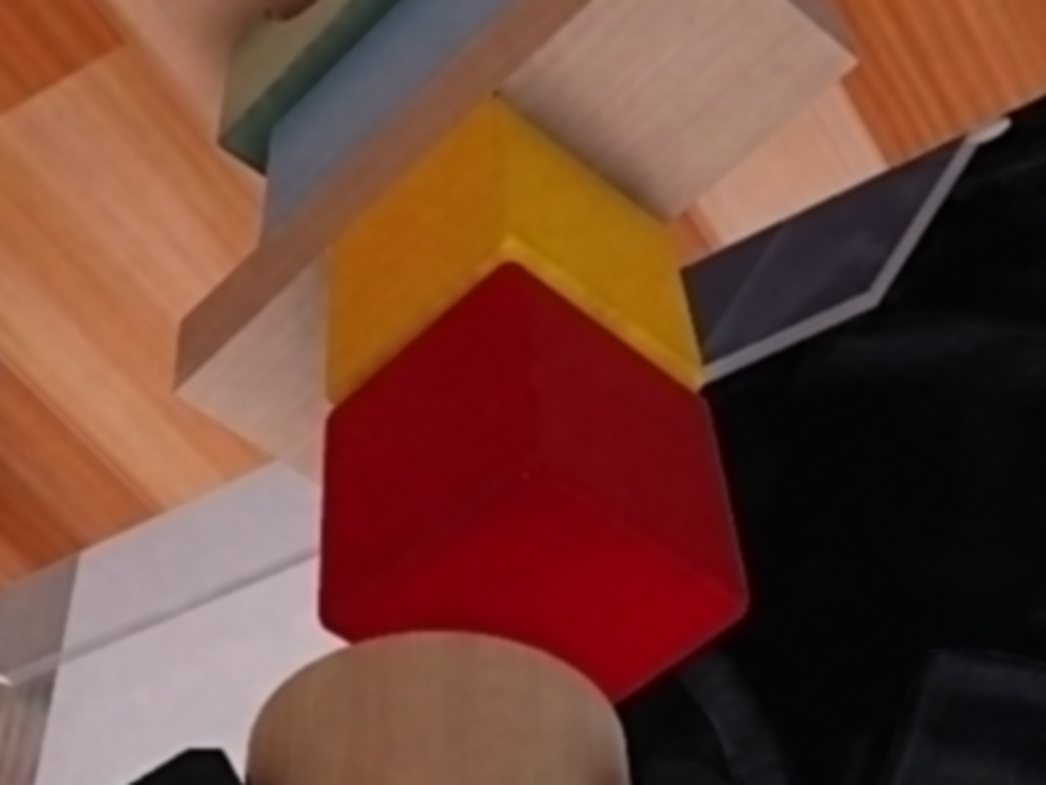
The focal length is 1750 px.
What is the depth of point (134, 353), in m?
0.31
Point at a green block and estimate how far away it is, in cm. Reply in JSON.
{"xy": [275, 79], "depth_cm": 24.8}
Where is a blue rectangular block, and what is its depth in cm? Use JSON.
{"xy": [434, 19], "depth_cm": 22.5}
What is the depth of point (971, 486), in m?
0.41
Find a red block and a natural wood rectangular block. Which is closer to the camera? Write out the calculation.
Red block: pixel (463, 491), depth ≈ 15.5 cm
Natural wood rectangular block: pixel (710, 76), depth ≈ 19.8 cm
Depths: 15.5 < 19.8
Closer to the camera: red block
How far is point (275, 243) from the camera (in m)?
0.22
